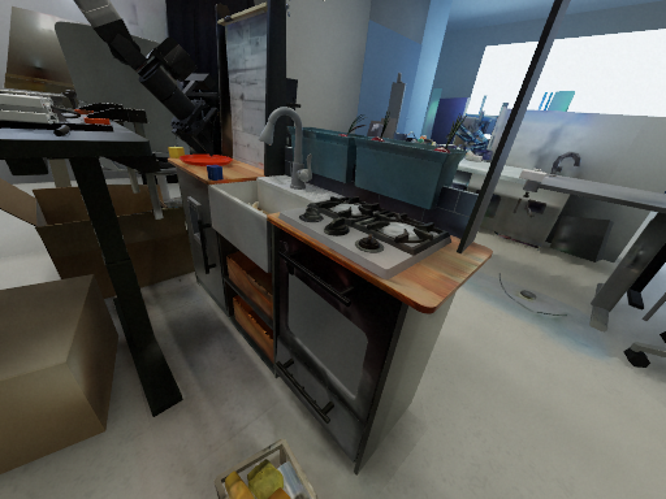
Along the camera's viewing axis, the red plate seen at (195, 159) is 100.7 cm out.
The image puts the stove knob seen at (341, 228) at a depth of 46.9 cm.
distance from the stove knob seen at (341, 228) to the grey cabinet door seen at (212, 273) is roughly 74.9 cm
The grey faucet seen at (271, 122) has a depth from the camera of 67.0 cm.
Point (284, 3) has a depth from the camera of 71.4 cm.
